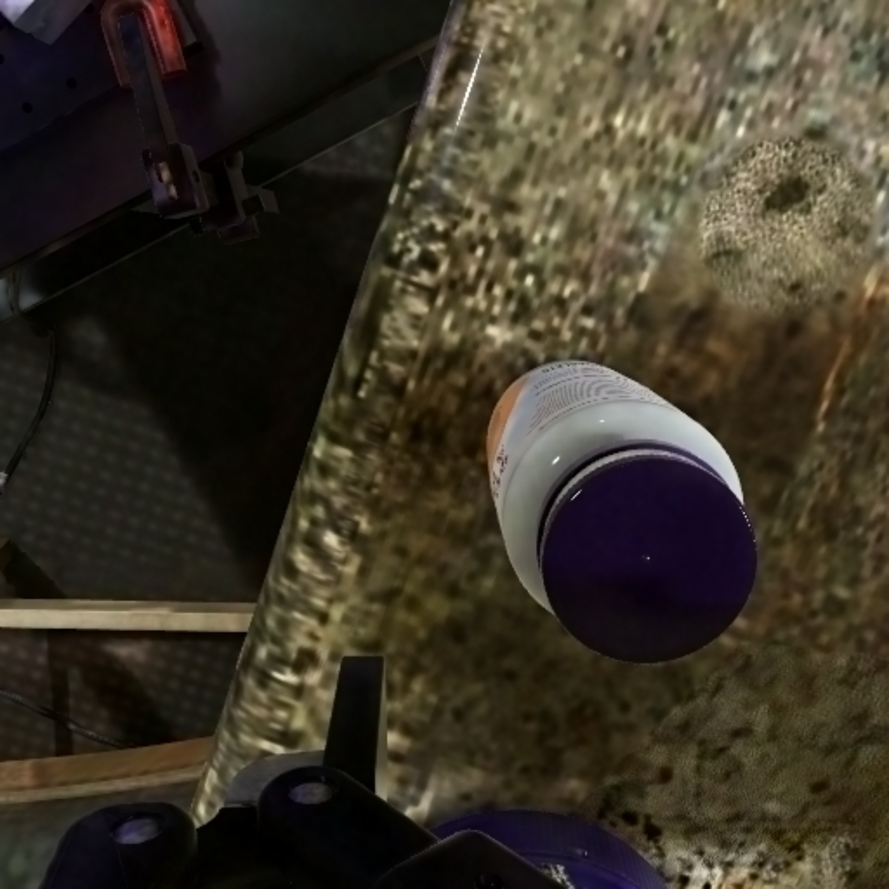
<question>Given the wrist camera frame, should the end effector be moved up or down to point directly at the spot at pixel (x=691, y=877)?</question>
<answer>down</answer>
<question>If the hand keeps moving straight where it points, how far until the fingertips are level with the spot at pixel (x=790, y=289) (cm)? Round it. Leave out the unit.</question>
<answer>10</answer>
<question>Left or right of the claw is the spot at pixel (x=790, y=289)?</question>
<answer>right</answer>
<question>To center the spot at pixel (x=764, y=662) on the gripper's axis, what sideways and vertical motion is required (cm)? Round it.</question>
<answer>right 6, down 5</answer>
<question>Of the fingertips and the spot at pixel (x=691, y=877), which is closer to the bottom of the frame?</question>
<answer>the spot at pixel (x=691, y=877)</answer>
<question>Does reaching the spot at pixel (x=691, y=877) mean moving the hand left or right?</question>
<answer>right</answer>
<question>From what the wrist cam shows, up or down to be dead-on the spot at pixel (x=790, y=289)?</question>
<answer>up</answer>
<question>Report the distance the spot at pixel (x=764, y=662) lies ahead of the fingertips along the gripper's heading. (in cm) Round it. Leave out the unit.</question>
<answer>11</answer>
